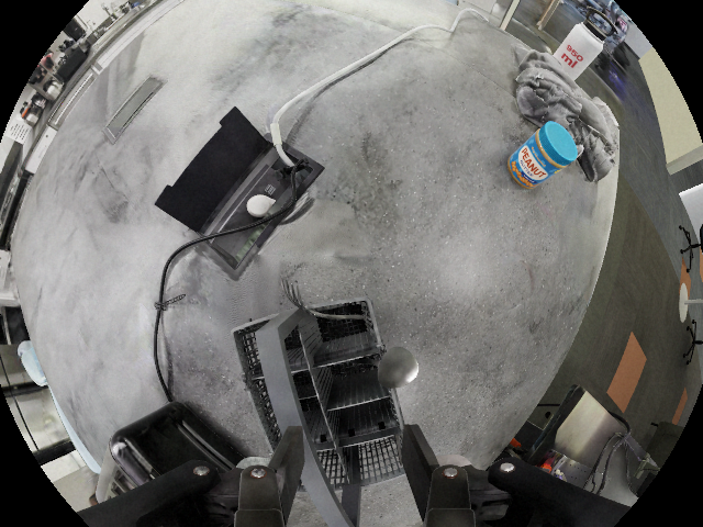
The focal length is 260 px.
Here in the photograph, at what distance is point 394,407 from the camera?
23.1 cm

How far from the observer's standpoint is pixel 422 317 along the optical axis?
0.36 metres

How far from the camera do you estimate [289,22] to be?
0.45 meters

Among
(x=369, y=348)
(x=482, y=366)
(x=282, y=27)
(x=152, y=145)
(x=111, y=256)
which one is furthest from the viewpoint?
(x=282, y=27)

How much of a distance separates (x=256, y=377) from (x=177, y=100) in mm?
624

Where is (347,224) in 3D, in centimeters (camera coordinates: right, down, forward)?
(-0.6, -5.8, 37.6)

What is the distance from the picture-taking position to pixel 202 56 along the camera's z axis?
444mm

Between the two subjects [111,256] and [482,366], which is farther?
[111,256]

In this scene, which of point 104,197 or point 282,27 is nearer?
point 104,197

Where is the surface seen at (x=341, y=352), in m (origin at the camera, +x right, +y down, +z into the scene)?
(-0.011, 0.095, 0.262)

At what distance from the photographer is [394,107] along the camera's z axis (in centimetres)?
40.5

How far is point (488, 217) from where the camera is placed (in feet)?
1.24

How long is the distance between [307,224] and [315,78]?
31.5 cm

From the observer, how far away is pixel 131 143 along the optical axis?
41.0 cm

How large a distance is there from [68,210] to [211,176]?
58.4cm

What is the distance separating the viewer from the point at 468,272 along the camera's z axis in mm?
366

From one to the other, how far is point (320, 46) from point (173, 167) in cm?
41.5
